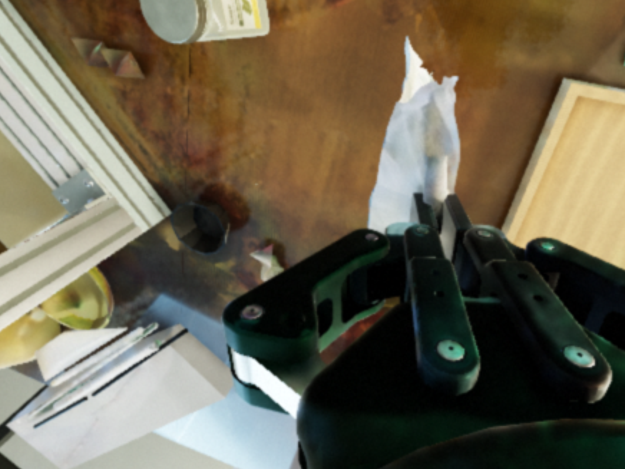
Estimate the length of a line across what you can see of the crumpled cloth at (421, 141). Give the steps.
Actual size ≈ 3.4 cm
Edges: (385, 133), (460, 150)
Size in the image = √((460 - 385)² + (150 - 133)²) = 77 px
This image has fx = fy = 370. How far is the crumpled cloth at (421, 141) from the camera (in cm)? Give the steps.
Depth = focal length × actual size / size in the image = 370 × 3.4 / 77 = 16.3 cm
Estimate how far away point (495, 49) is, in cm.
30.7
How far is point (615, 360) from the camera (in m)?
0.082
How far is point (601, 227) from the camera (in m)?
0.347
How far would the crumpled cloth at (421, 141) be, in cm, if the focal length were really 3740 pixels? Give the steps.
Depth = focal length × actual size / size in the image = 3740 × 3.4 / 77 = 165.1 cm
